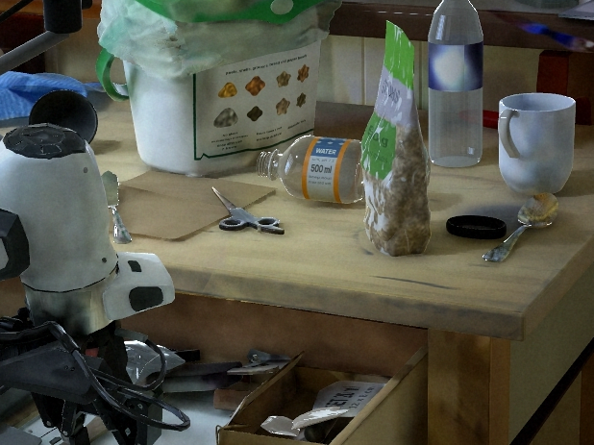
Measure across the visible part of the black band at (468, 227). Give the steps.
Physical size ≈ 6.1 cm
Edge pixels: (445, 227), (507, 227)
Size in the image = 507 − 445 = 62 px
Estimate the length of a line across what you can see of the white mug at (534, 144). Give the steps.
Physical size ≈ 7.9 cm
Edge pixels: (499, 144), (573, 144)
Size in the image = 573 − 499 = 74 px
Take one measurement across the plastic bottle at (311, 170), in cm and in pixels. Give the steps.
Physical size ≈ 6.8 cm
Edge pixels: (309, 199), (315, 136)
Size in the image = √((315 − 309)² + (199 − 136)²) = 63 px
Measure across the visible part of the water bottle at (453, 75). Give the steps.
Physical size ≈ 6.2 cm
Edge pixels: (427, 75), (483, 75)
Size in the image = 483 − 427 = 56 px
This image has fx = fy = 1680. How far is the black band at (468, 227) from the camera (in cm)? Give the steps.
Distance = focal length × physical size ÷ size in the image = 1680 × 6.1 ÷ 62 = 165.3 cm
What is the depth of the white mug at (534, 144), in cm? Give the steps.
Distance = focal length × physical size ÷ size in the image = 1680 × 7.9 ÷ 74 = 179.4 cm
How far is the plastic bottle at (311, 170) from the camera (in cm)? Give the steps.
Distance = focal length × physical size ÷ size in the image = 1680 × 6.8 ÷ 63 = 181.3 cm
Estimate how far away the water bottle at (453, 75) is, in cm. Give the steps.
Distance = focal length × physical size ÷ size in the image = 1680 × 6.2 ÷ 56 = 186.0 cm
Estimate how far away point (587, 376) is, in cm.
208.8
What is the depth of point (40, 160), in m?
1.405
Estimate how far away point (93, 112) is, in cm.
203.3
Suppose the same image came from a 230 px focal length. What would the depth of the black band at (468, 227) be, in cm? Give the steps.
Distance = focal length × physical size ÷ size in the image = 230 × 6.1 ÷ 62 = 22.6 cm
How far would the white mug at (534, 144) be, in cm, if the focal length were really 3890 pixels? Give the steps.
Distance = focal length × physical size ÷ size in the image = 3890 × 7.9 ÷ 74 = 415.3 cm
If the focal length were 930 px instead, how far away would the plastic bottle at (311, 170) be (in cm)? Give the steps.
Distance = focal length × physical size ÷ size in the image = 930 × 6.8 ÷ 63 = 100.4 cm
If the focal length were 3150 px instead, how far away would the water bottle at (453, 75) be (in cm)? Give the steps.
Distance = focal length × physical size ÷ size in the image = 3150 × 6.2 ÷ 56 = 348.8 cm
